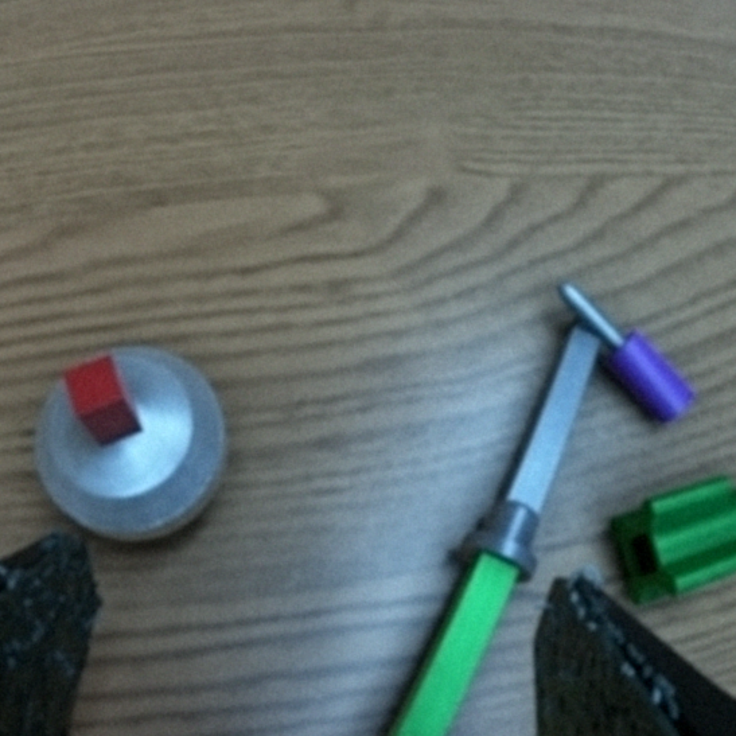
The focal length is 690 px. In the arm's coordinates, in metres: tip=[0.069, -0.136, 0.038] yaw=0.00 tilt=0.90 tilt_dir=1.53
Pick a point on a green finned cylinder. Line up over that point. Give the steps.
Green finned cylinder: pixel (707, 517)
Where the gripper would land: (307, 625)
Offset right in the picture ≈ 0.099 m
Offset up in the picture ≈ 0.028 m
Picture right, in the arm's axes = (cos(yaw), sin(yaw)) = (cos(0.00), sin(0.00)) = (1.000, 0.000)
Picture up, in the arm's axes = (-sin(yaw), cos(yaw)) = (0.000, 1.000)
Move = offset right * picture right + offset up * picture up = 0.099 * (1.000, 0.000) + 0.028 * (0.000, 1.000) = (0.099, 0.028) m
New position = tip + move = (0.069, -0.136) + (0.099, 0.028) = (0.168, -0.108) m
Length of the move = sqrt(0.099^2 + 0.028^2) = 0.103 m
Lined up before the move (within 0.02 m)? 0.103 >= 0.02, so no
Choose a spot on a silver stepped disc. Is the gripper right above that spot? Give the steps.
Silver stepped disc: pixel (162, 439)
Where the gripper would land: (307, 625)
Offset right in the picture ≈ -0.034 m
Offset up in the picture ≈ 0.032 m
Picture right, in the arm's axes = (cos(yaw), sin(yaw)) = (cos(0.00), sin(0.00)) = (1.000, 0.000)
Picture up, in the arm's axes = (-sin(yaw), cos(yaw)) = (0.000, 1.000)
Move = offset right * picture right + offset up * picture up = -0.034 * (1.000, 0.000) + 0.032 * (0.000, 1.000) = (-0.034, 0.032) m
New position = tip + move = (0.069, -0.136) + (-0.034, 0.032) = (0.035, -0.104) m
Length of the move = sqrt((-0.034)^2 + 0.032^2) = 0.047 m
Lined up (within 0.02 m)? 0.047 >= 0.02, so no
